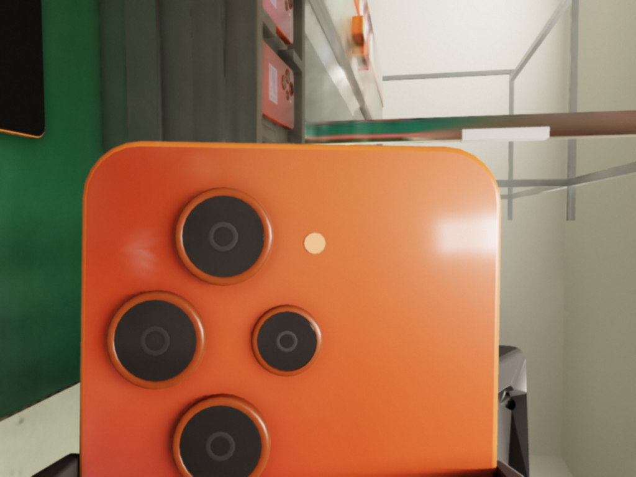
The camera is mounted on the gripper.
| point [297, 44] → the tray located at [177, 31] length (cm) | 22.4 |
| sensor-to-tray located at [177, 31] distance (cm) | 50.2 |
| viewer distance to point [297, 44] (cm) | 68.8 |
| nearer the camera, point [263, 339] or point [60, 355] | point [263, 339] |
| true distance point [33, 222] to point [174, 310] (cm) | 39.8 |
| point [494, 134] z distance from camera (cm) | 119.1 |
